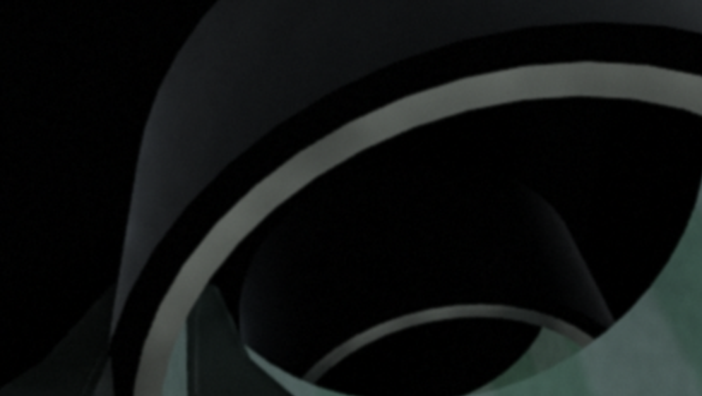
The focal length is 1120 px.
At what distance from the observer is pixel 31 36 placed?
230 millimetres

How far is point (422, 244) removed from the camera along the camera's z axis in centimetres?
23.3

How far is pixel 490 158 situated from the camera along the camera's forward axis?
26.3 cm

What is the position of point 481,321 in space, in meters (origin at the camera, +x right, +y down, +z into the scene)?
(0.033, 0.032, 0.291)

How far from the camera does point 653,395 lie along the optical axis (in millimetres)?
163

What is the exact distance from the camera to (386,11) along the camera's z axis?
111 millimetres

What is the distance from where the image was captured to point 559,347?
284 mm

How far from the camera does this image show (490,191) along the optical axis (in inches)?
10.01

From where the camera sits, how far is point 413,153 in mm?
259

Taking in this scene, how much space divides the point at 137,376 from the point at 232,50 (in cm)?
3.8

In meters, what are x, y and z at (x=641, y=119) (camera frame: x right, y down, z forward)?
(0.062, -0.017, 0.250)

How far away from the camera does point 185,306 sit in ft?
0.369

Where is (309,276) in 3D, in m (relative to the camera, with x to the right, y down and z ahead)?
(-0.009, 0.017, 0.240)
